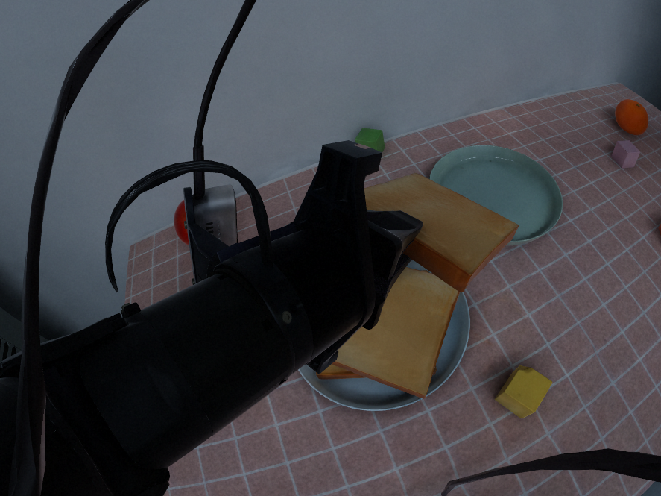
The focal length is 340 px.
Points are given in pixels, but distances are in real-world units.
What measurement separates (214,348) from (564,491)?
318 mm

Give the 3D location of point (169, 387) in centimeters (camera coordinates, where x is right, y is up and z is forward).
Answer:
(-5.0, -4.3, 9.0)

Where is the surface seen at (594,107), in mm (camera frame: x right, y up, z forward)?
(545, 296, 501)

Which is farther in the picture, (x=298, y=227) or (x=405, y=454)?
(x=405, y=454)

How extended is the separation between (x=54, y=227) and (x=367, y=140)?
1.719 ft

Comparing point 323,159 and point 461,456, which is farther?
point 461,456

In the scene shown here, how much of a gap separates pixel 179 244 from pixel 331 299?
40.2 cm

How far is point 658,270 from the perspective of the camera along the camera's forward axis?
282mm

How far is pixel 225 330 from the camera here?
0.109 m

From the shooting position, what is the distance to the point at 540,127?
0.481 m

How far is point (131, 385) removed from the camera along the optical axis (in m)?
0.085

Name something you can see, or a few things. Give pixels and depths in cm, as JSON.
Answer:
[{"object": "orange fruit", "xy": [628, 110], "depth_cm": 40.8}, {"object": "pink block", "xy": [630, 154], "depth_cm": 36.8}, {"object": "yellow block", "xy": [523, 390], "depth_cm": 23.2}]

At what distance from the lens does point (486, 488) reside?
215mm

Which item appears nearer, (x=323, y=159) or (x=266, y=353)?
(x=266, y=353)

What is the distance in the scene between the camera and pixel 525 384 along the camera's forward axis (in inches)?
9.22

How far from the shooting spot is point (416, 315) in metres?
0.284

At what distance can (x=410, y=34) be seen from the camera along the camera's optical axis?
400 millimetres

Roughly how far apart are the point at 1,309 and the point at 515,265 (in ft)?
2.596
